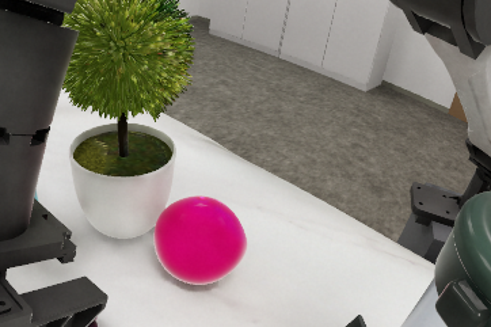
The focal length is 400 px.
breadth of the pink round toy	7.1 cm.
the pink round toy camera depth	28.8 cm.
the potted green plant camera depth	25.7 cm.
